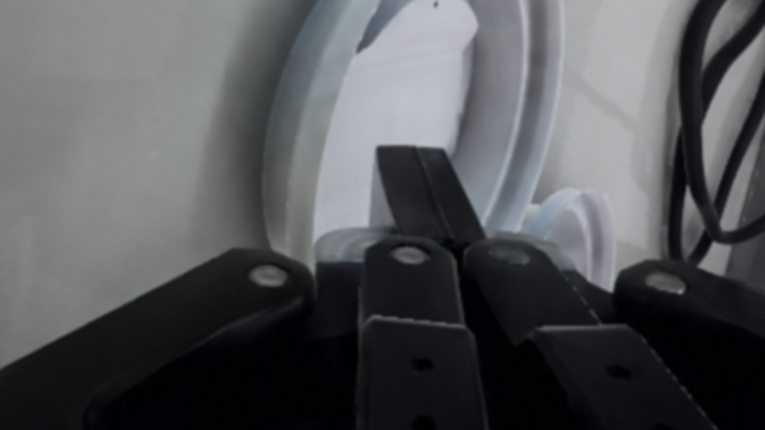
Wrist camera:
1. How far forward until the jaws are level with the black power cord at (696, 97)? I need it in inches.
7.1 inches
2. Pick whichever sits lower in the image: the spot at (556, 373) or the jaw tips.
the spot at (556, 373)
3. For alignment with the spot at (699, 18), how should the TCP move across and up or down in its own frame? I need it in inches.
5.1 inches to the right; 0.7 inches down
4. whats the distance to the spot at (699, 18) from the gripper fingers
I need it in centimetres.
22.6 centimetres
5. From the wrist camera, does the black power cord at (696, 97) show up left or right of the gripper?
right
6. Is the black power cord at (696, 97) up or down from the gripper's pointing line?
down
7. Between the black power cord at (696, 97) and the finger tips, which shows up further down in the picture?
the finger tips
